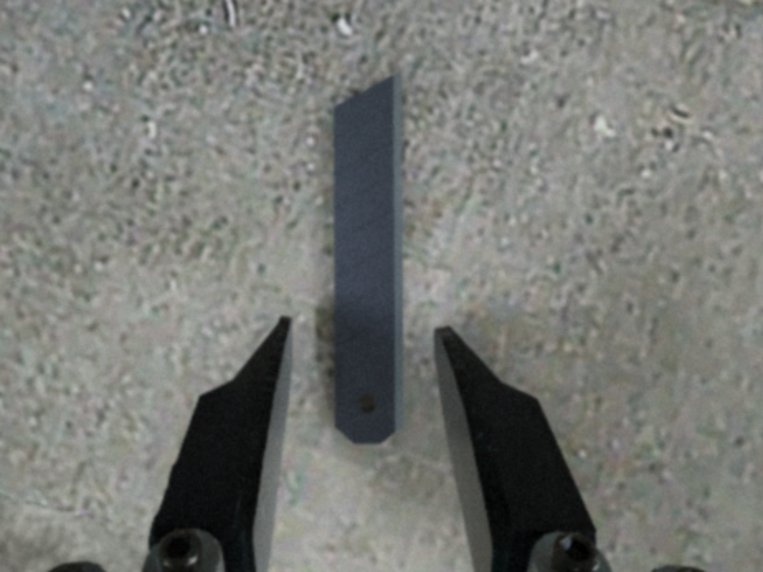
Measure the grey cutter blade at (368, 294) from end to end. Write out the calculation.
True span ~ 9.3 cm
Edge pixels: (368, 88), (368, 444)
Span in the image = 444 - 88 = 356 px
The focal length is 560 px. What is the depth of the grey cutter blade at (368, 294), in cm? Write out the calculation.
Distance = focal length * true span / span in the image = 560 * 9.3 / 356 = 14.6 cm
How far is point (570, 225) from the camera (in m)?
0.15
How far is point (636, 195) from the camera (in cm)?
14.9
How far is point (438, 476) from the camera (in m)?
0.15
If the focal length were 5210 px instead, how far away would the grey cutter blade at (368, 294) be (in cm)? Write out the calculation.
Distance = focal length * true span / span in the image = 5210 * 9.3 / 356 = 136.1 cm
